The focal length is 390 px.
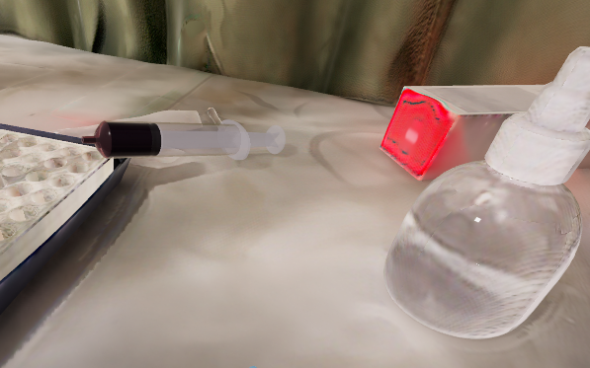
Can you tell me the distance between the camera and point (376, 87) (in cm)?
45.0

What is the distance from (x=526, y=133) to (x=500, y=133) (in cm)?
1.0

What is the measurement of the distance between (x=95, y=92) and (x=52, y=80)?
0.191ft

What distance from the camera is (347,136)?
367 millimetres

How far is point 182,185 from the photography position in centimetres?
25.4

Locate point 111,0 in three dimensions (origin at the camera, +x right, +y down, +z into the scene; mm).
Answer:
(-231, -226, 480)

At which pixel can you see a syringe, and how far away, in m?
(111, 145), 0.209 m

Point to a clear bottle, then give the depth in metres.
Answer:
[449,252], 0.169 metres

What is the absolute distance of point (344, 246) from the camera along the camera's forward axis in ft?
0.75

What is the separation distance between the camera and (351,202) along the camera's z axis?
0.890 ft

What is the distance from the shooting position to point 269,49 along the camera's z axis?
0.49 meters

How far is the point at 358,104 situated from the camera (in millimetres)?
447

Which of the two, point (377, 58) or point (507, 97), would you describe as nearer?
point (507, 97)

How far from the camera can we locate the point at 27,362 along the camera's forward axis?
127 millimetres

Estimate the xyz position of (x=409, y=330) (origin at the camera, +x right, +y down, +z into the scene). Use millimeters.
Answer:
(49, 67, 184)

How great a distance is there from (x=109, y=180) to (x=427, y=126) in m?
0.22

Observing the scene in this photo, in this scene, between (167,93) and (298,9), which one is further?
(298,9)

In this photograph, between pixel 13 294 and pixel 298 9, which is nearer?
pixel 13 294

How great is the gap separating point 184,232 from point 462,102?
217 millimetres
